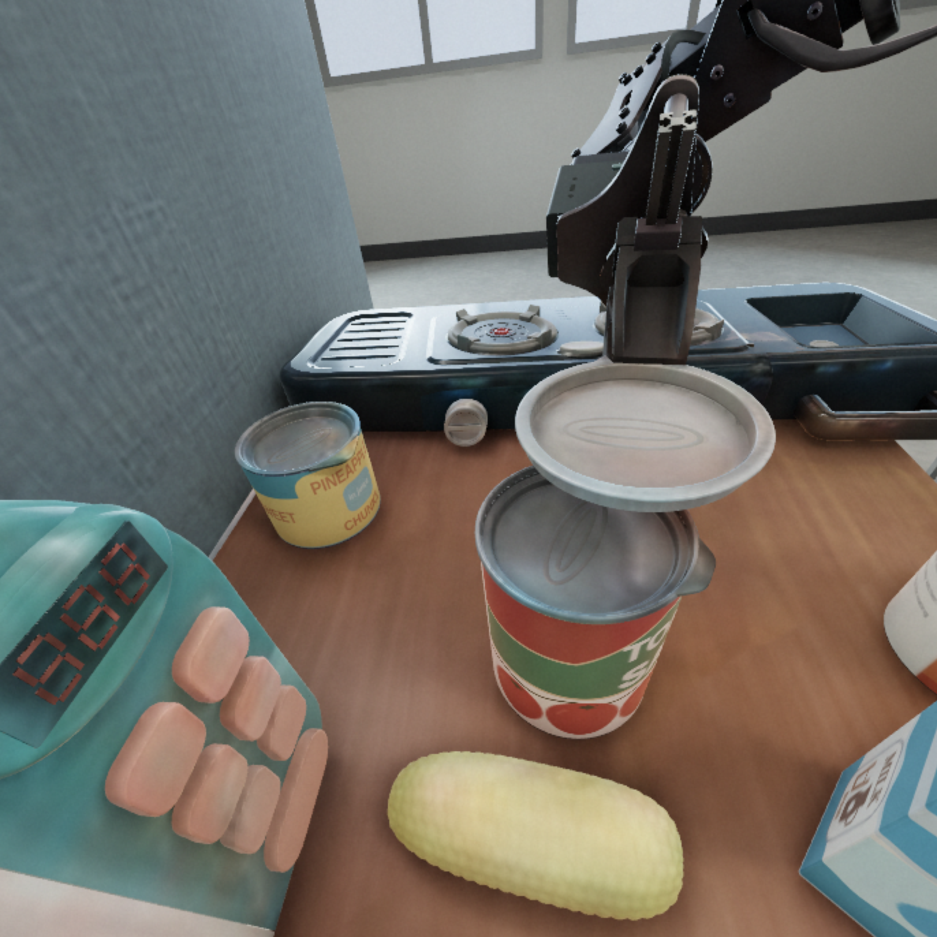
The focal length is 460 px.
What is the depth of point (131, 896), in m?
0.09
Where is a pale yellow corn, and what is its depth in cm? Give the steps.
Location: (492, 798)
Edge pixels: (390, 790), (682, 870)
Apparent size = sqrt((682 - 390)^2 + (870 - 790)^2) = 303 px
Real size: about 8.3 cm
Distance from the camera = focal length * real size / apparent size = 460 * 8.3 / 303 = 12.6 cm
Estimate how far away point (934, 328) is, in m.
0.28
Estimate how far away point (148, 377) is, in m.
0.23
